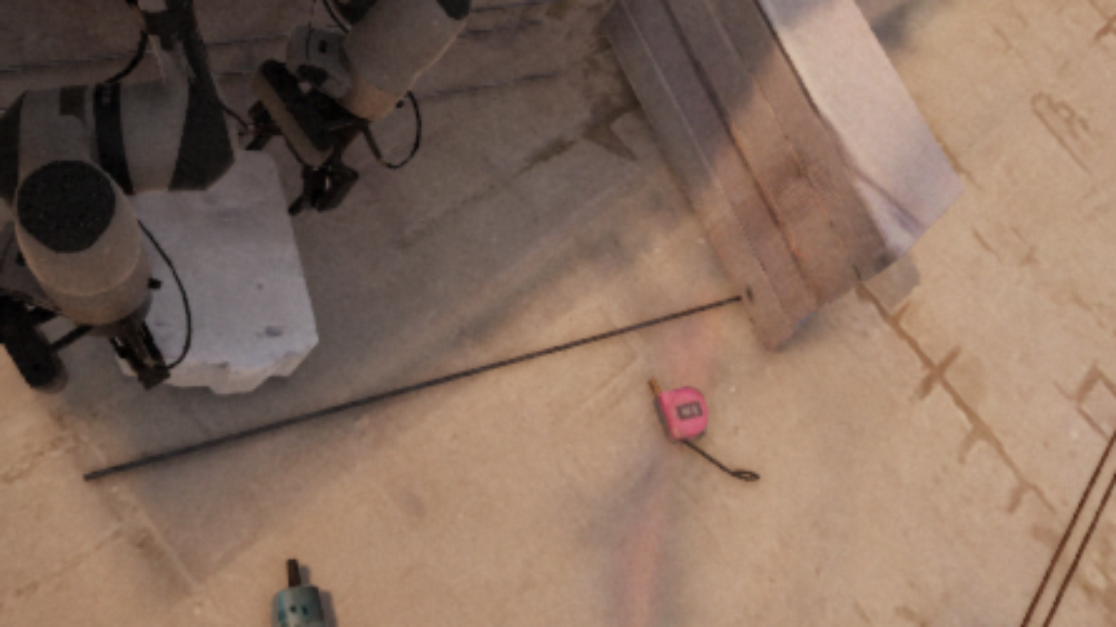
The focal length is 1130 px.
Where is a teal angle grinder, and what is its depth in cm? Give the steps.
Pixel: (299, 613)
Edges: (270, 614), (325, 614)
Apparent size = 325 - 270 = 55 px
Actual size ≈ 5.3 cm
Depth = focal length · actual size / apparent size = 1130 · 5.3 / 55 = 108.9 cm
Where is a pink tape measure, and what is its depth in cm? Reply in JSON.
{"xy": [678, 412], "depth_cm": 149.9}
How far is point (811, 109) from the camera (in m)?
1.527
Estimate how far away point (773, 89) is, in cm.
157.5
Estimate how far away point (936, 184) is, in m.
1.560
